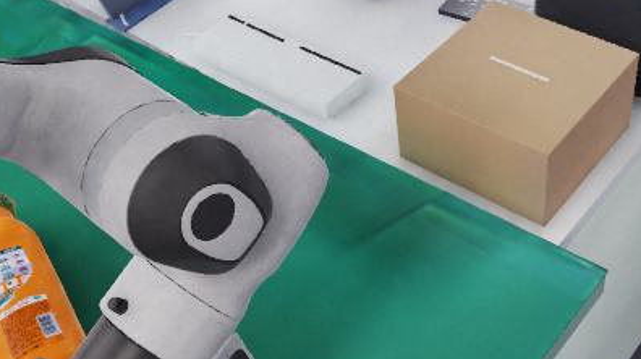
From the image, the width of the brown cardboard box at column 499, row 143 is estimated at 25 cm.
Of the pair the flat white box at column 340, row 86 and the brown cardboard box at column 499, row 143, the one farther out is the flat white box.
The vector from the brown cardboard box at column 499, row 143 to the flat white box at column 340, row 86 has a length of 29 cm.
